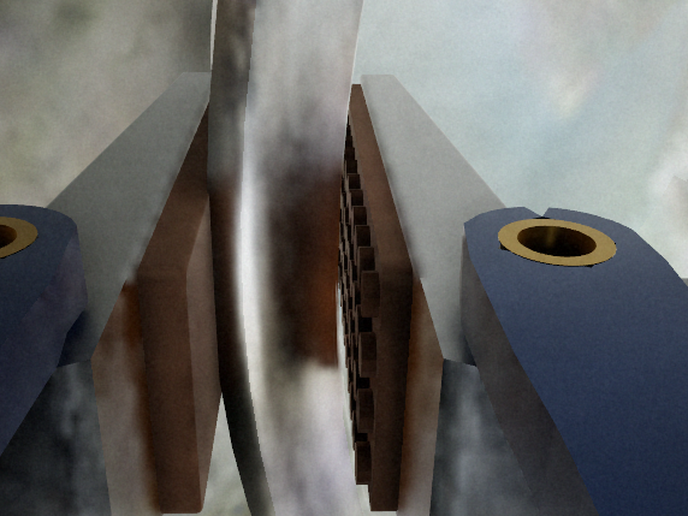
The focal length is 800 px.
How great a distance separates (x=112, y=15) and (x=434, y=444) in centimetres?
12.2

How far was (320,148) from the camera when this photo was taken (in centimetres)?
6.4

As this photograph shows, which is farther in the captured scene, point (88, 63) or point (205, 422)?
point (88, 63)

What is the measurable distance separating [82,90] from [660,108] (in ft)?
0.550

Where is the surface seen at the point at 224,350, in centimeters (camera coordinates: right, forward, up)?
(-1.0, 6.8, -0.8)

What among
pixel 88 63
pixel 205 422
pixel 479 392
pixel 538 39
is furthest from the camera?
pixel 538 39

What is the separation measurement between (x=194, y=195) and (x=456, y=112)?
135mm

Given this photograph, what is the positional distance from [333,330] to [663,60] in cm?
19.1

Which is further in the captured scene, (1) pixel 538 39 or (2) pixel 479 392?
(1) pixel 538 39

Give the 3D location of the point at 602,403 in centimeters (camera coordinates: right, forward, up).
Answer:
(0.9, 2.9, -0.5)

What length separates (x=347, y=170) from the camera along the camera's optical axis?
0.074 metres

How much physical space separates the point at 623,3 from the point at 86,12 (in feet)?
0.456

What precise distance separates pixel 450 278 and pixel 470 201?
0.044 feet

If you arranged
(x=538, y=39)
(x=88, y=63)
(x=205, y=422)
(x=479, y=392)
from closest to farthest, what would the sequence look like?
(x=479, y=392)
(x=205, y=422)
(x=88, y=63)
(x=538, y=39)

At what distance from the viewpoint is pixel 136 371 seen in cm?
5.0

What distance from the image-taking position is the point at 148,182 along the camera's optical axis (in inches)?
2.43

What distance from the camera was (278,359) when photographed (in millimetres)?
69

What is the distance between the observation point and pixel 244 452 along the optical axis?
0.242 ft

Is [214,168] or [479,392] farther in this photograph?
[214,168]

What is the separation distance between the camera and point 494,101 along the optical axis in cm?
19.5

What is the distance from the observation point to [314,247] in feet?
0.219

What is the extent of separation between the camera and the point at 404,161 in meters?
0.068

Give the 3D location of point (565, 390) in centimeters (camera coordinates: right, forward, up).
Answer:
(0.8, 2.9, -0.5)
